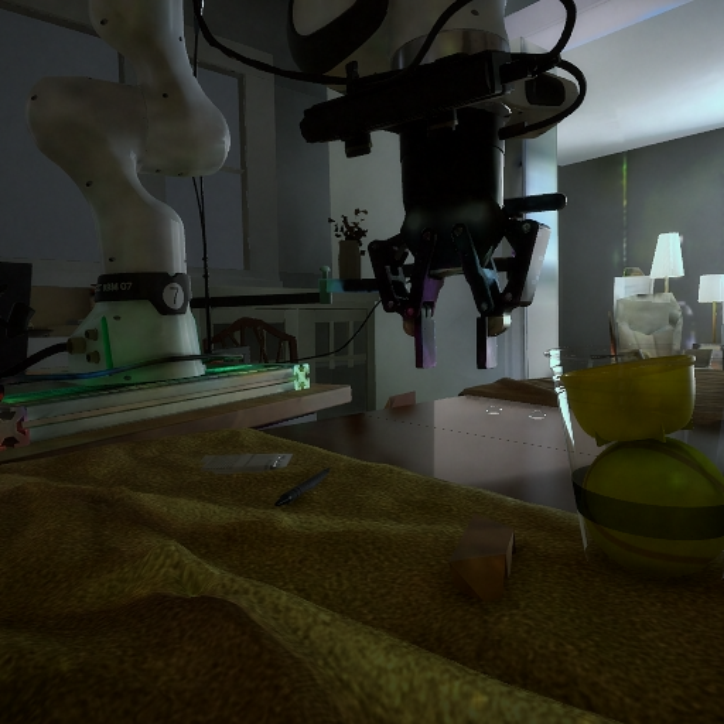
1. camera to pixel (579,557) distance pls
0.285 m
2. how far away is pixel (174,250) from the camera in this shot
0.780 m
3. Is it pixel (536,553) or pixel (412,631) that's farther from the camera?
Pixel (536,553)
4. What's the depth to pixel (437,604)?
0.251 m
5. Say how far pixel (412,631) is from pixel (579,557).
0.097 m
